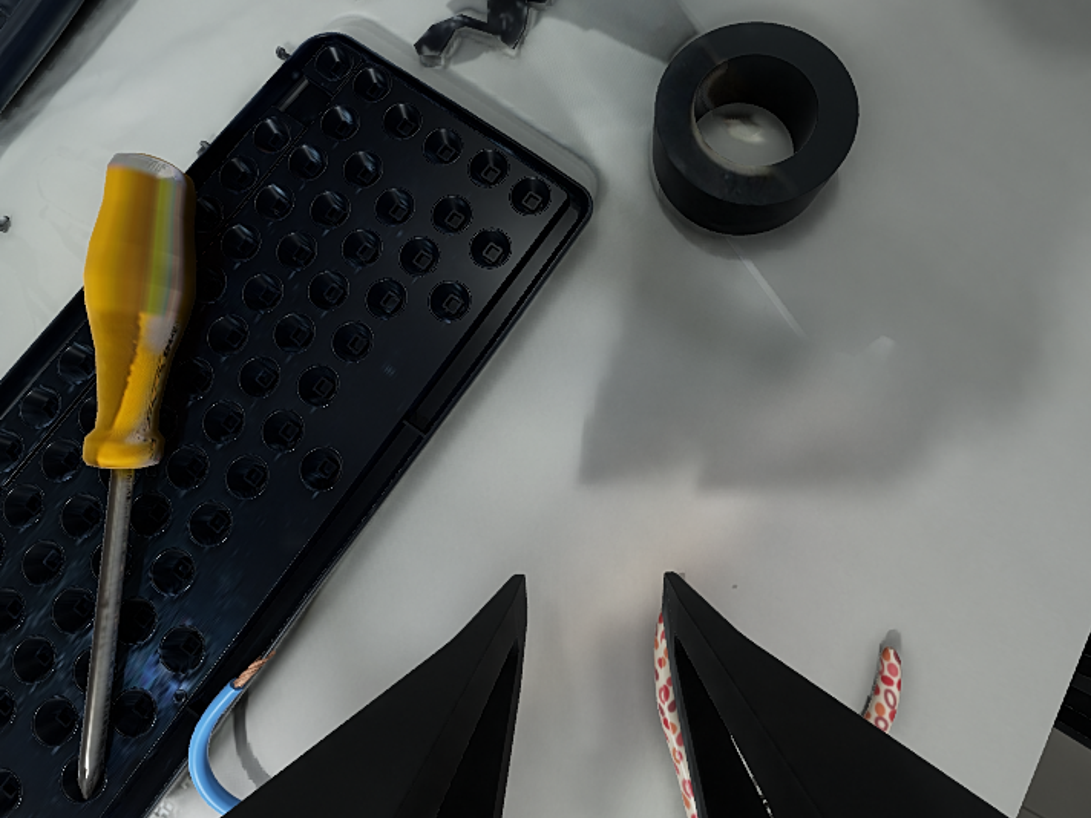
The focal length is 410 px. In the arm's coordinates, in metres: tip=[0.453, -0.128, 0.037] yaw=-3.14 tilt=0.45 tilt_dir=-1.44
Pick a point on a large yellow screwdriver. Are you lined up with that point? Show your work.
Large yellow screwdriver: pixel (147, 196)
Spot straight below the gripper: (598, 562)
Error right in the image ≈ -0.137 m
Error up in the image ≈ 0.117 m
Image right, in the arm's axes = (cos(yaw), sin(yaw)) = (cos(-3.14), sin(-3.14)) = (-1.000, -0.002)
Image up, in the arm's axes = (-sin(yaw), cos(yaw)) = (0.002, -1.000)
Move = error right · image right + error up · image up = -0.137 · (-1.000, -0.002) + 0.117 · (0.002, -1.000) = (0.137, -0.117) m
Target = tip + move = (0.453, -0.128) + (0.137, -0.117) = (0.590, -0.245) m
Distance to move = √(0.137² + (-0.117)²) = 0.180 m
Lined up (within 0.02 m)? 0.180 ≥ 0.02, so no
